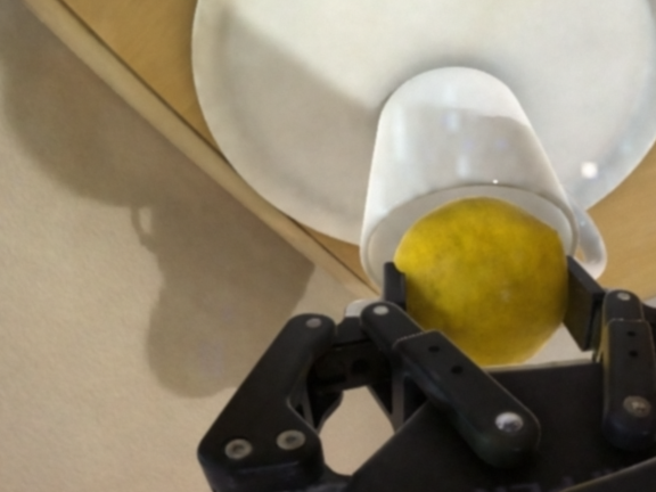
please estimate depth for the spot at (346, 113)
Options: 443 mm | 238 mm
238 mm

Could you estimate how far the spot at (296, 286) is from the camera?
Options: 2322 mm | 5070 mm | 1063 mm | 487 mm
487 mm

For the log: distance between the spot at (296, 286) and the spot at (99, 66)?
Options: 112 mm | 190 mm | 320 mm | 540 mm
320 mm

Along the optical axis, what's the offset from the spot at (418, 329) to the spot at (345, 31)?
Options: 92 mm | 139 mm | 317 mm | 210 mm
92 mm

